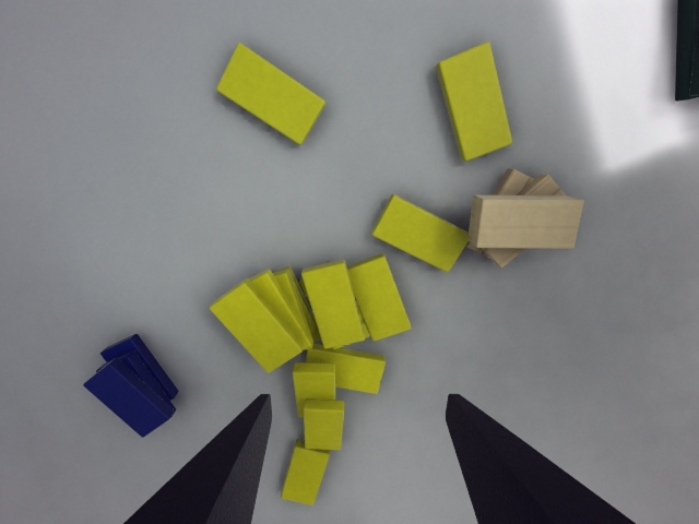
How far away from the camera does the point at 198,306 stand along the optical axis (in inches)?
7.50

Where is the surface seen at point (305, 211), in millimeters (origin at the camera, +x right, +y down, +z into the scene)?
(-22, -25, 176)

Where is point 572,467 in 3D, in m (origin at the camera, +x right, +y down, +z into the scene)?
(0.135, 0.125, 0.228)

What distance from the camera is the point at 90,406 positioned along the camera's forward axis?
209mm

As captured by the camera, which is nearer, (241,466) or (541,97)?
(241,466)

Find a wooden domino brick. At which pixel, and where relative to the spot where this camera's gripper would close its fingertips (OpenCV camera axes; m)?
(528, 218), offset (0.069, -0.059, 0.043)

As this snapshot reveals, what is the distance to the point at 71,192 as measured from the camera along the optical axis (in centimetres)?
17.1

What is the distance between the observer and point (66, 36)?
150mm

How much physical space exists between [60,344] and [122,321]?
4.1 cm

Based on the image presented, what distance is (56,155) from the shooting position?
0.165m

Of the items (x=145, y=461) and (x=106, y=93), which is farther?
(x=145, y=461)

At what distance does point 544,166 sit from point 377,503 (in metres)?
0.222

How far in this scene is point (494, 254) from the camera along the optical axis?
0.554ft

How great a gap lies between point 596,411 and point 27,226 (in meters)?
0.322

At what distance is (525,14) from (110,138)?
0.188 meters

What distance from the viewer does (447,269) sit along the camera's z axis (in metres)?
0.178

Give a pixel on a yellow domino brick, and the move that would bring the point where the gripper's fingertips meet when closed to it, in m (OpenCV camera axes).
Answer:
(262, 76), offset (-0.039, -0.119, 0.043)

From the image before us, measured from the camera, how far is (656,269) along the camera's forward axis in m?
0.189

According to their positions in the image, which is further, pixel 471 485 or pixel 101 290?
pixel 101 290
